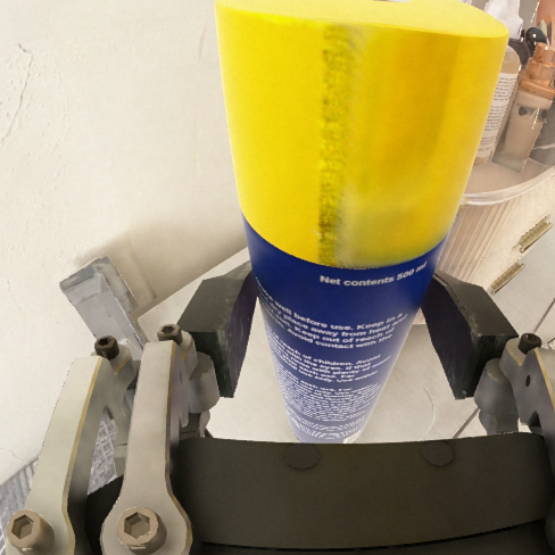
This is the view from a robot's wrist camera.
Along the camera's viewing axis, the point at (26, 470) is 36 centimeters out.
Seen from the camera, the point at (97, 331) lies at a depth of 32 centimeters.
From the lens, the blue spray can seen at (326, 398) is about 14 centimeters away.
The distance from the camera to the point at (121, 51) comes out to 21 centimeters.
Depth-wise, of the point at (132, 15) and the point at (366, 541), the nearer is the point at (366, 541).
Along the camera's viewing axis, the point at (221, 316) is 8 centimeters out.
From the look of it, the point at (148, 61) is 22 centimeters from the camera.
